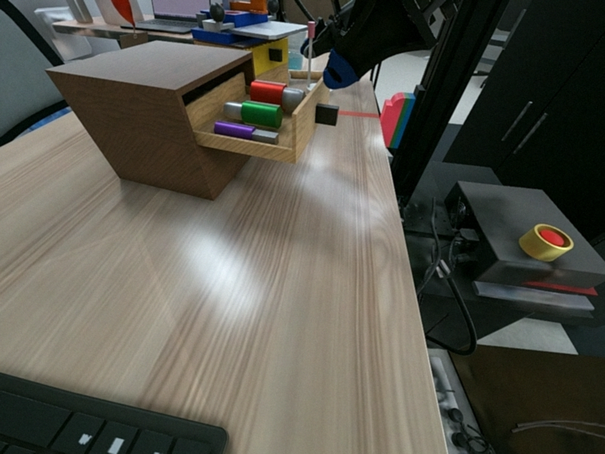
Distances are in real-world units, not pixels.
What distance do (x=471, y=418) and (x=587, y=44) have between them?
117.4 cm

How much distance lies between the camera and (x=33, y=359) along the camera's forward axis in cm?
16.7

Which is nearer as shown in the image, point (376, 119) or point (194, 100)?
point (194, 100)

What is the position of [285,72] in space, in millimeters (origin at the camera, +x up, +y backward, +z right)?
(326, -479, -36)

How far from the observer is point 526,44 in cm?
88.1

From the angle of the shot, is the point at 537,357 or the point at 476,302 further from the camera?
the point at 537,357

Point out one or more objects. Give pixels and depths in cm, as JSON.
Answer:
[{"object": "green cylinder", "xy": [272, 112], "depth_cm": 23.8}, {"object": "sheet", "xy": [280, 29], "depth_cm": 37.5}, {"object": "chest", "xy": [156, 106], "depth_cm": 20.8}]

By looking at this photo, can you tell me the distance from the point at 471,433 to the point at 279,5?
1791 millimetres

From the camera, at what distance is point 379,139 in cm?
40.6

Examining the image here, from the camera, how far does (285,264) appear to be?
227mm

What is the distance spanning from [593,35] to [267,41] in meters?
0.942

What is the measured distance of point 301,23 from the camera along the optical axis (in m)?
1.239

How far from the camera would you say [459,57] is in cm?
35.7

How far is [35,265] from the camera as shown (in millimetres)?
218

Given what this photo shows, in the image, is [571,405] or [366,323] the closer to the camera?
[366,323]

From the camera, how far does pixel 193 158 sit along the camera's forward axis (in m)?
0.241

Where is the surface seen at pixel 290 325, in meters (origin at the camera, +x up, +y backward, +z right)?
(-0.082, -0.188, -0.010)

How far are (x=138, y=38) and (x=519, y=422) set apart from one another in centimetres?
133.5
